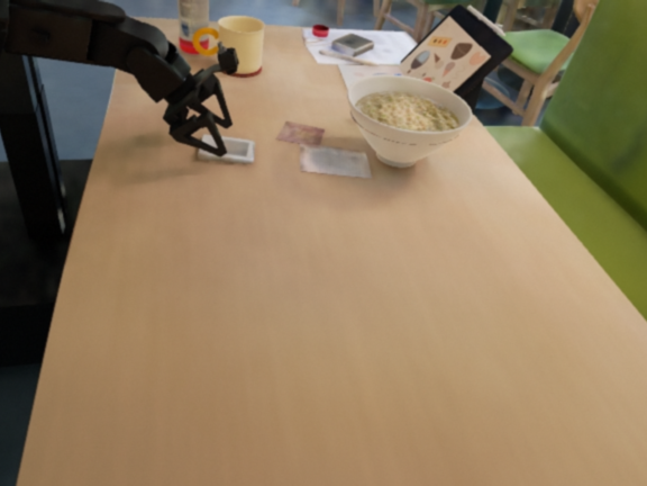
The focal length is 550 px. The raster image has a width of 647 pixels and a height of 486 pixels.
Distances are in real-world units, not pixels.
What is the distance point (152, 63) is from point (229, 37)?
0.36m

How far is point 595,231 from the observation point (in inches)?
54.53

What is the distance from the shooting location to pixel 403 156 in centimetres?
89.8

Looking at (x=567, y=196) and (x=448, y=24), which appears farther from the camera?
(x=567, y=196)

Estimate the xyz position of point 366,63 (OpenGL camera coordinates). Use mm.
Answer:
(97, 407, -1255)

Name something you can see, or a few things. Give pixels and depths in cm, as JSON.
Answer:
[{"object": "small dark grey box", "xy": [352, 42], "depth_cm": 131.2}, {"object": "cream mug", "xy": [249, 34], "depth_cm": 108.6}, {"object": "black tablet", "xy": [494, 45], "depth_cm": 108.0}, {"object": "small grey-white paper slip", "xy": [315, 159], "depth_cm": 92.6}, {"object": "pinkish brown paper slip", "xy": [317, 133], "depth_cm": 99.5}, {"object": "white bowl", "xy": [388, 122], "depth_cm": 89.6}]

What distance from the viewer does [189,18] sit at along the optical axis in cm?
113.9

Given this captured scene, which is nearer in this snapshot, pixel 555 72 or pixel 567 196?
pixel 567 196

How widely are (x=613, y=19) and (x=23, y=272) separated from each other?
5.415ft

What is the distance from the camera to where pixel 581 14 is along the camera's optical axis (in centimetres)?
208.1

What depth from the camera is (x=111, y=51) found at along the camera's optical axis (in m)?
0.77

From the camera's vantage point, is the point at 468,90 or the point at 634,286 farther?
the point at 634,286

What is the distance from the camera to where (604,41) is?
1537mm

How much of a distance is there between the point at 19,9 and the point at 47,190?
70.3cm

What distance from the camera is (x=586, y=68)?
1.60 metres

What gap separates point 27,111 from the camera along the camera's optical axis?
46.03 inches

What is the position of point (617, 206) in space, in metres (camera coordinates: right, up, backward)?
(0.778, 0.097, -1.491)

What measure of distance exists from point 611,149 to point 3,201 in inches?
65.04
